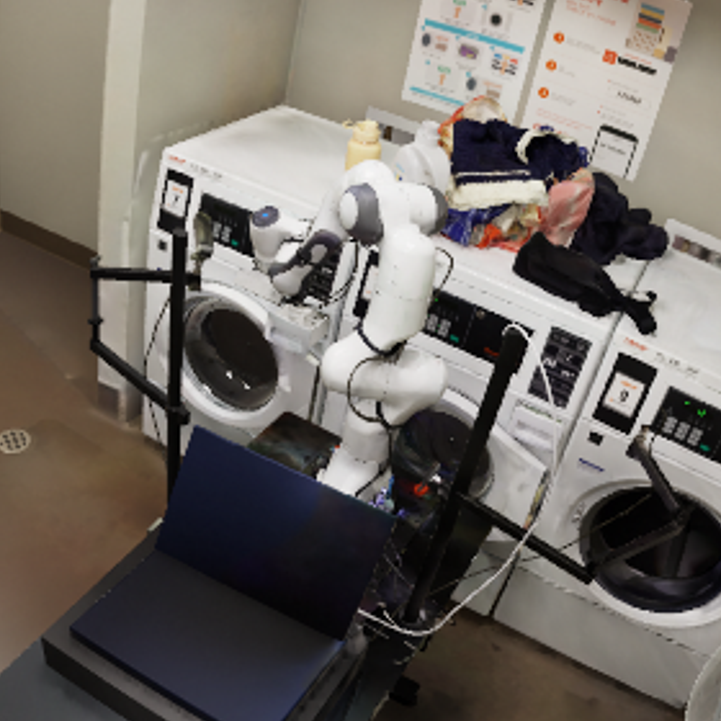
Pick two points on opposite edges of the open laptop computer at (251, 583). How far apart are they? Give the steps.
Physical size ≈ 44.8 cm
Opposite edges: (177, 705), (316, 479)
Size in pixels = √((316 − 177)² + (705 − 479)²) = 265 px
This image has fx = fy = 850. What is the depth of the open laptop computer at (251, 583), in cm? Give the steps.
Distance from the camera = focal length × physical size ÷ size in pixels = 850 × 44.8 ÷ 265 = 143.7 cm
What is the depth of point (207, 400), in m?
2.70
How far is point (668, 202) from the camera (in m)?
2.55
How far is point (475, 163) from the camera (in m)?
2.17
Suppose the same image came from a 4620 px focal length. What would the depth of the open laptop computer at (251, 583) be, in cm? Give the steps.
Distance from the camera = focal length × physical size ÷ size in pixels = 4620 × 44.8 ÷ 265 = 781.0 cm
